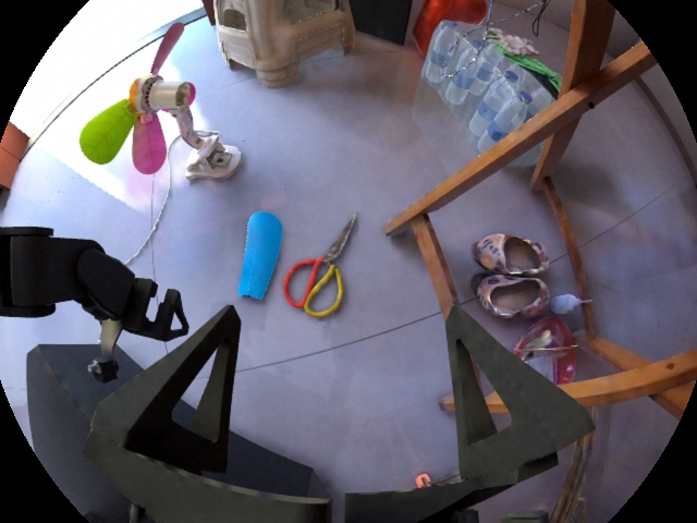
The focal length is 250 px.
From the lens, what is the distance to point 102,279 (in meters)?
0.169

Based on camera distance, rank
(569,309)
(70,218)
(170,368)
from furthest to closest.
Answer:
(70,218) → (569,309) → (170,368)

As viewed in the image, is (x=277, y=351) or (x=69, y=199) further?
(x=69, y=199)

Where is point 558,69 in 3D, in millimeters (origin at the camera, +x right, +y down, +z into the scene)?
(1037, -951, 678)

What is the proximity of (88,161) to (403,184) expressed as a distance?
3.556ft

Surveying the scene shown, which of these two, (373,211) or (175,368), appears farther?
(373,211)

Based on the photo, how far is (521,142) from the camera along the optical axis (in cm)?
23.0

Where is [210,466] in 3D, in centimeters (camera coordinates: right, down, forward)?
(-5.6, 8.3, 6.8)

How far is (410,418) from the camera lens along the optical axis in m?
0.393

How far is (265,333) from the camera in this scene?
0.424 m

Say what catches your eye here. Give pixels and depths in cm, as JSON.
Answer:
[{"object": "blue plastic fan blade", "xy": [261, 258], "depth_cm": 44.0}, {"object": "colorful toy fan", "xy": [158, 95], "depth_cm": 26.2}, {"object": "patterned slipper", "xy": [529, 264], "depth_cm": 45.3}, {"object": "folding wooden table", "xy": [557, 117], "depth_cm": 18.4}]

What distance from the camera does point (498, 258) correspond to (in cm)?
42.5

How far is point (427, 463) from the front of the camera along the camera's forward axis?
36.9cm

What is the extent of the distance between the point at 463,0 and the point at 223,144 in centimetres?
70.4

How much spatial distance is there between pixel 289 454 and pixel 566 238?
70.0cm

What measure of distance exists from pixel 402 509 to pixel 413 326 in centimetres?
38.6

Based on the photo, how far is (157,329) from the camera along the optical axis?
22.7cm

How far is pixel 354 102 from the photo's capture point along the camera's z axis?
1.774 feet
